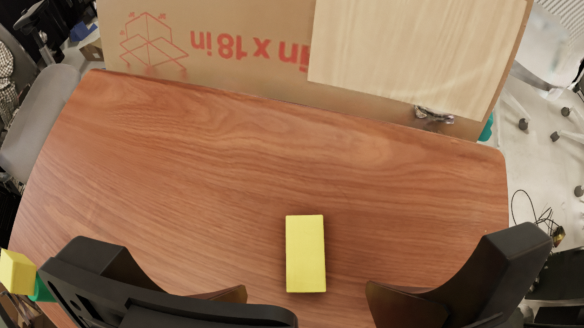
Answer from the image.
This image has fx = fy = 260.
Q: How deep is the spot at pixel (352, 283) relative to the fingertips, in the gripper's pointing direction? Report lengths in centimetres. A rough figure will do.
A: ~3 cm
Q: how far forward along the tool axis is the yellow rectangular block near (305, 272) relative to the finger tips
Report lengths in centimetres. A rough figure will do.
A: ~3 cm
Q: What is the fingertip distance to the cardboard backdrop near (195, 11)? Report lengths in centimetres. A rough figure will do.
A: ~31 cm
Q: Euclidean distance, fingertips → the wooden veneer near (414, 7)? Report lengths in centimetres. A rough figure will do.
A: ~25 cm
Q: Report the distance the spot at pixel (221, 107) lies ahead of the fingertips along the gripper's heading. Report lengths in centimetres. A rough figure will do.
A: ~15 cm
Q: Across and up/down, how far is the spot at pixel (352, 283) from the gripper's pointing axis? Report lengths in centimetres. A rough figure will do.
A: right 4 cm and down 3 cm
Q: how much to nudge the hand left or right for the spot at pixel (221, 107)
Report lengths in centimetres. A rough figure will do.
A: left 8 cm
